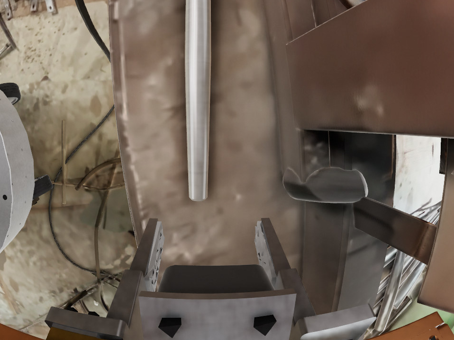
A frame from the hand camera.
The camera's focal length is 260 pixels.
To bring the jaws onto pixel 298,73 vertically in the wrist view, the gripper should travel 8 centimetres up.
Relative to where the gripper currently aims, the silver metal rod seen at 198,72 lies 1 centimetre to the left and 8 centimetres up.
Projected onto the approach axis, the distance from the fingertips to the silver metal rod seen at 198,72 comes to 4 centimetres.
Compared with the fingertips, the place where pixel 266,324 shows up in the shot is lower.
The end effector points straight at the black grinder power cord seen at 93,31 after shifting 13 centimetres to the left and 11 centimetres up.
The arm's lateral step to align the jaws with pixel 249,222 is 3 centimetres to the right.
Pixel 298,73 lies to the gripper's right.
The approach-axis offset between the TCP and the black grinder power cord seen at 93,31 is 18 centimetres.
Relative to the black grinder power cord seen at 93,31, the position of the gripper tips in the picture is lower.
